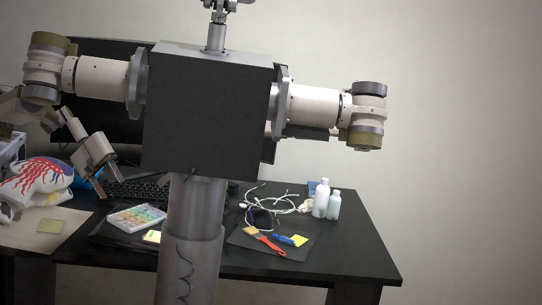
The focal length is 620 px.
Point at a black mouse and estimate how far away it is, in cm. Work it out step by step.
Location: (263, 219)
Edge pixels: (250, 218), (273, 218)
Size in pixels = 273 − 250 = 23 px
Physical size ≈ 7.4 cm
Distance = focal length × physical size / size in pixels = 620 × 7.4 / 23 = 199.5 cm
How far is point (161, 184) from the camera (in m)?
1.937
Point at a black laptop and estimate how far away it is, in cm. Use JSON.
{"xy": [101, 230], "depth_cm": 181.7}
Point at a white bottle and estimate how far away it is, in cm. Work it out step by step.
Location: (319, 207)
Edge pixels: (318, 217), (325, 177)
Size in pixels = √((325 − 318)² + (217 − 177)²) = 41 px
Physical size ≈ 14.2 cm
Distance = focal length × physical size / size in pixels = 620 × 14.2 / 41 = 214.7 cm
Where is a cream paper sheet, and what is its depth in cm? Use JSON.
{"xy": [10, 236], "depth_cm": 175.6}
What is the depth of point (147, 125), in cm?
138.2
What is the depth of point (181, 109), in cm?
137.3
